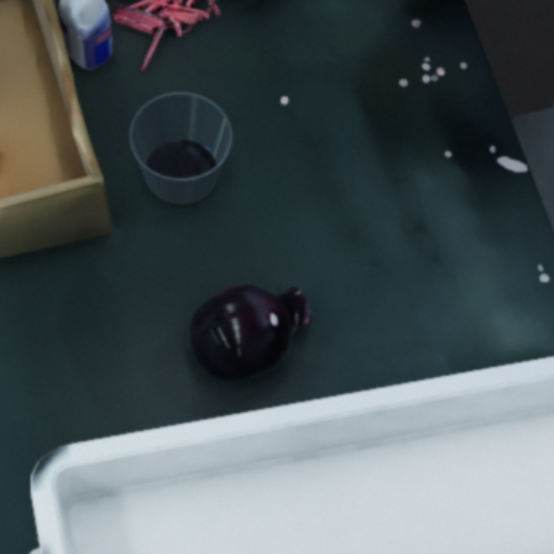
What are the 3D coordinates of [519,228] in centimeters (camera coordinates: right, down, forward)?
(15.9, -3.2, 116.8)

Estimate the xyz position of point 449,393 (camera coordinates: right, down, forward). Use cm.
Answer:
(9.3, 6.3, 96.1)

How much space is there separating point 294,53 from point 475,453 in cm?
35.2

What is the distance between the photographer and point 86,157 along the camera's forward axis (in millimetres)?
1095

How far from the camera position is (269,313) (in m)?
1.076

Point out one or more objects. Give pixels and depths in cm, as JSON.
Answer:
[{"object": "white tray", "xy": [177, 525], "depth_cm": 96.9}]

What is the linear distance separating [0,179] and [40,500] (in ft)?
0.998

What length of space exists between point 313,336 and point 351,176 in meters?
0.120

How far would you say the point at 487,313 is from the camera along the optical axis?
1138 millimetres

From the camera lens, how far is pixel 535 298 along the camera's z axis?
3.756 feet

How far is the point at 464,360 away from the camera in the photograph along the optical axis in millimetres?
1123

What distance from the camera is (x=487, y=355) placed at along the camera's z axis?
112.5 cm

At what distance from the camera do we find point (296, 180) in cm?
117.7

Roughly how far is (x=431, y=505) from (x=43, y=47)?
43.6cm

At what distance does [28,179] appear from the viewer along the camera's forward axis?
1163 millimetres
